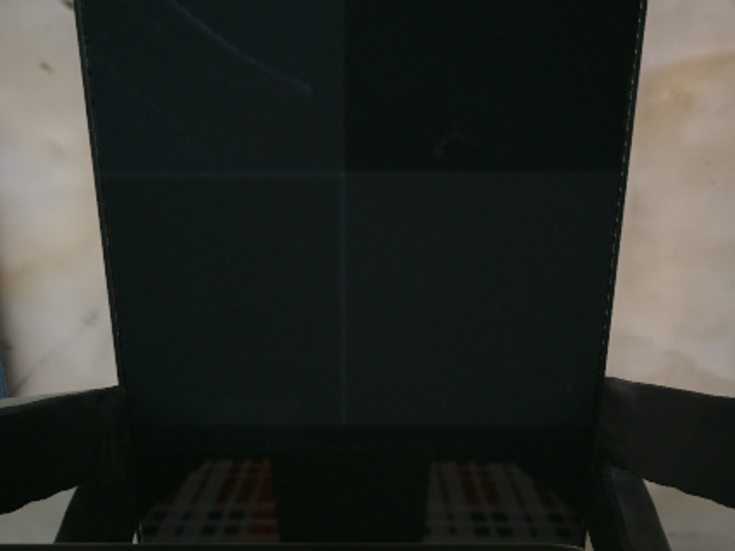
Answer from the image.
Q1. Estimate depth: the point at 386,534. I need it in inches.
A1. 4.0 in.

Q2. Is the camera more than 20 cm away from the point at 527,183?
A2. No.

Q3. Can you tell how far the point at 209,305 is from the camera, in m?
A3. 0.091 m.

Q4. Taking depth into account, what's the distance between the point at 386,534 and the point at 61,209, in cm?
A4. 8.7 cm.

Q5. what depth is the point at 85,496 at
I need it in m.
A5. 0.096 m.

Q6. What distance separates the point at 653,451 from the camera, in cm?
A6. 8.0 cm.

